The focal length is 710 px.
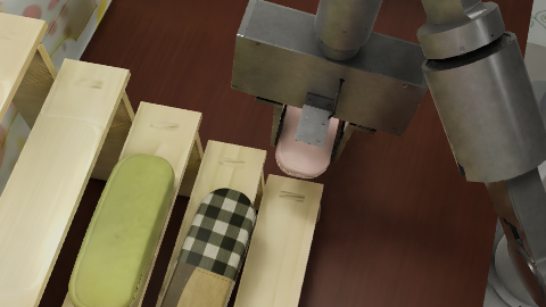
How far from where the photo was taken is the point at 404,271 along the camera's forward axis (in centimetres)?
85.1

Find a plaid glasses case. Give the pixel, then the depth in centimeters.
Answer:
(223, 231), 72.3 centimeters

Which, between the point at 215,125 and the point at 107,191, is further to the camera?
the point at 215,125

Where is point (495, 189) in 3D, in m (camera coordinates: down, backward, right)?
(0.028, -0.546, 0.173)

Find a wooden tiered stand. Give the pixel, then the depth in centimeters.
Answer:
[41, 207], 64.9 centimeters

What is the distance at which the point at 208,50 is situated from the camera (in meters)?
1.006

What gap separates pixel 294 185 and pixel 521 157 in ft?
1.250

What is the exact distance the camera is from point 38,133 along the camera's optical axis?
684 millimetres

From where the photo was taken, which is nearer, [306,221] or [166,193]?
[166,193]

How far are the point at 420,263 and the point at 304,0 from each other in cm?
42.6

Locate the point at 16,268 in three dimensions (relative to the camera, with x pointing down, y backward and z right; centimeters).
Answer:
(9.7, -62.4, -21.7)

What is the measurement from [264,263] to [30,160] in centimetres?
27.9

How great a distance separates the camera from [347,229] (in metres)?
0.878

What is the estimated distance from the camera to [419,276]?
84.7cm

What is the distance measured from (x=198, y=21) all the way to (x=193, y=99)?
0.134 m

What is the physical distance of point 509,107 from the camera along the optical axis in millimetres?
490

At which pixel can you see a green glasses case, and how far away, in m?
(99, 271), 0.645 m

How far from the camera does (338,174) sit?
2.991ft

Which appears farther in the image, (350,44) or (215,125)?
(215,125)

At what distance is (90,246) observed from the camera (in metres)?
0.656
